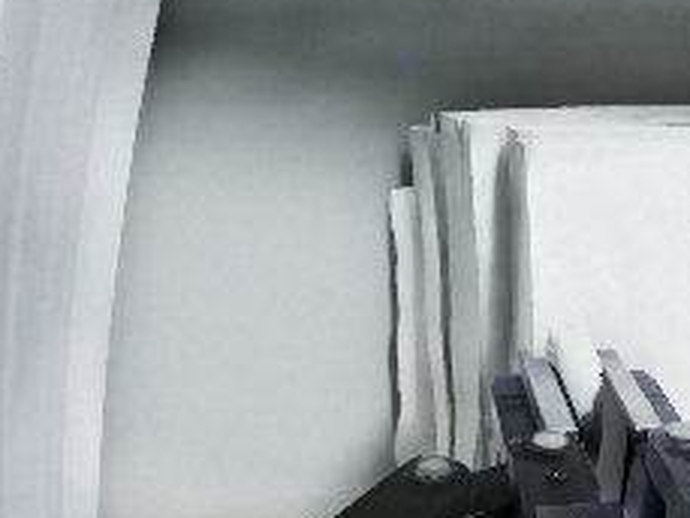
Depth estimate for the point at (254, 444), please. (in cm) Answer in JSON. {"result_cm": 20.6}
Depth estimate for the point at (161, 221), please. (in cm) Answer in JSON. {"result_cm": 18.4}
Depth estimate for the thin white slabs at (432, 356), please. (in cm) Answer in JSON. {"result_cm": 20.1}
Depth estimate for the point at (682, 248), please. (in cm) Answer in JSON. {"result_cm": 15.4}
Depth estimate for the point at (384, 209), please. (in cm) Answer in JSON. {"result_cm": 19.6}
